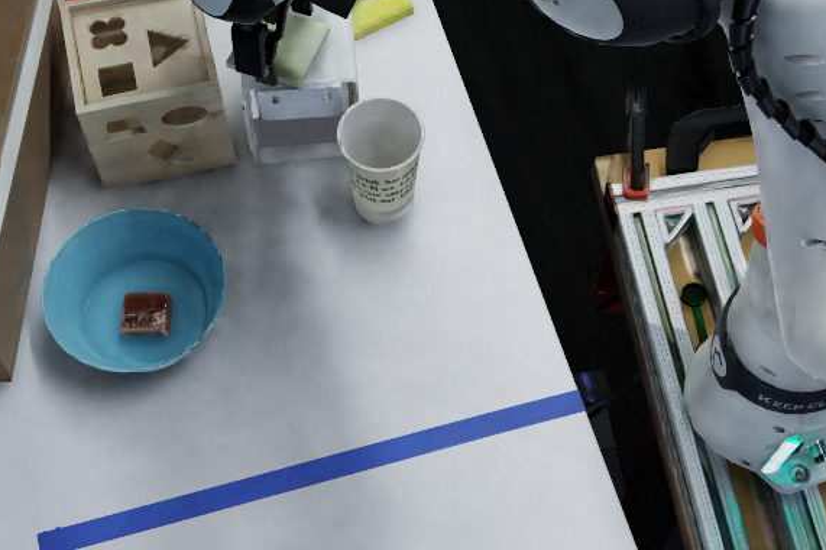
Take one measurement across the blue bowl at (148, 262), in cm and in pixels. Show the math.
Actual size ~ 17.4 cm
Edges: (42, 290), (225, 290)
Size in pixels = 225 - 42 = 183 px
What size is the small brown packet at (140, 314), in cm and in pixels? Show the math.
Actual size ~ 4.9 cm
Edges: (121, 314), (172, 314)
Size in pixels = 172 - 121 = 51 px
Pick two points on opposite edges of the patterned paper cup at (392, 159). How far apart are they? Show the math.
Actual size ~ 7.4 cm
Edges: (344, 159), (419, 159)
Size in pixels = 419 - 344 = 75 px
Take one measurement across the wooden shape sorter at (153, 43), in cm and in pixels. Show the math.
Actual size ~ 12.1 cm
Edges: (79, 58), (199, 35)
Size in pixels = sqrt((199 - 79)**2 + (58 - 35)**2) = 122 px
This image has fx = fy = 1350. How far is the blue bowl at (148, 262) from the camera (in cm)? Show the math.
Depth = focal length * actual size / size in pixels = 1350 * 17.4 / 183 = 128.4 cm
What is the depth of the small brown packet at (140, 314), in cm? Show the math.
Depth = focal length * actual size / size in pixels = 1350 * 4.9 / 51 = 129.7 cm
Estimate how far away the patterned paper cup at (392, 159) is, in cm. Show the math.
Depth = focal length * actual size / size in pixels = 1350 * 7.4 / 75 = 133.2 cm
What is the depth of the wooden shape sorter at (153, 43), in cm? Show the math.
Depth = focal length * actual size / size in pixels = 1350 * 12.1 / 122 = 133.9 cm
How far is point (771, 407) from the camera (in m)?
1.118
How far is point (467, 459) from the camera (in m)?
1.283
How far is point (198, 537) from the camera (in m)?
1.242
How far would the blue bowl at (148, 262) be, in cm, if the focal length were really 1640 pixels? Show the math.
Depth = focal length * actual size / size in pixels = 1640 * 17.4 / 183 = 155.9 cm
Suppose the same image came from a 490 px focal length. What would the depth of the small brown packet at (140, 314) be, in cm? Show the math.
Depth = focal length * actual size / size in pixels = 490 * 4.9 / 51 = 47.1 cm
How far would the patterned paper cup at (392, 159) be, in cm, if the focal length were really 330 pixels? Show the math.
Depth = focal length * actual size / size in pixels = 330 * 7.4 / 75 = 32.6 cm
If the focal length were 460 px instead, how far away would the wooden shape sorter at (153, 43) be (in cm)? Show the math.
Depth = focal length * actual size / size in pixels = 460 * 12.1 / 122 = 45.6 cm
